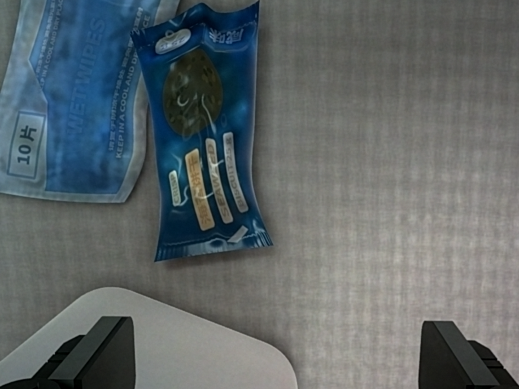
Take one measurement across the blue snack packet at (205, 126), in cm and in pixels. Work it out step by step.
Real size ≈ 11.9 cm
Edges: (193, 6), (219, 251)
Apparent size = √((219 - 193)² + (251 - 6)²) = 246 px
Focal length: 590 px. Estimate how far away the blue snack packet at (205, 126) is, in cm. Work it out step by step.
Depth = focal length · real size / apparent size = 590 · 11.9 / 246 = 28.5 cm
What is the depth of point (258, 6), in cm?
27.7
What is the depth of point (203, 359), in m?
0.268
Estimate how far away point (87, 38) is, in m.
0.286
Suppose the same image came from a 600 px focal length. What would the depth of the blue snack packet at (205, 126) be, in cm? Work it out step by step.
Depth = focal length · real size / apparent size = 600 · 11.9 / 246 = 29.0 cm
